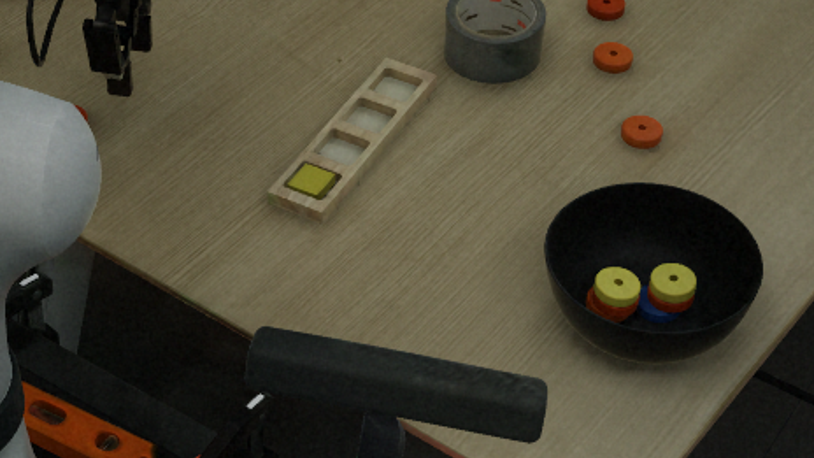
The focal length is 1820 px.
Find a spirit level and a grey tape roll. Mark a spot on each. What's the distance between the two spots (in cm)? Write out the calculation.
Spirit level: at (109, 444), depth ~ 139.0 cm
Grey tape roll: at (523, 53), depth ~ 167.0 cm
Gap across the image ~ 46.1 cm
Depth gap = 167.0 - 139.0 = 28.0 cm
Distance = sqrt(gap across the image**2 + depth gap**2) = sqrt(46.1**2 + 28.0**2) = 53.9 cm
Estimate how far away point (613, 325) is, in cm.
136.7
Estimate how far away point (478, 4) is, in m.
1.722
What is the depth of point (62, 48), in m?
1.700
